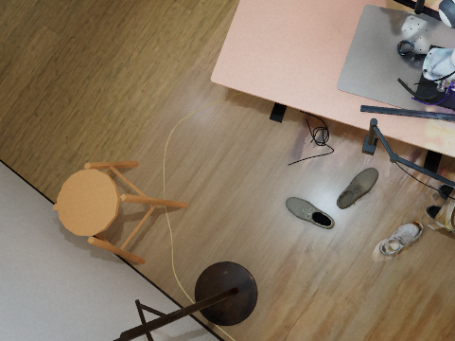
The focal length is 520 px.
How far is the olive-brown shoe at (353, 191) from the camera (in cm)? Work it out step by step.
Actual size: about 31.0 cm
Edge pixels: (338, 207), (376, 169)
Size in pixels = sqrt((376 - 338)^2 + (207 - 169)^2) = 54 px
Distance = focal length * actual size / size in pixels = 520 * 31.0 / 54 = 298.5 cm
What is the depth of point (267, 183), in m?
3.096
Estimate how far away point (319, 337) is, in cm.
287.2
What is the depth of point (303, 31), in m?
2.399
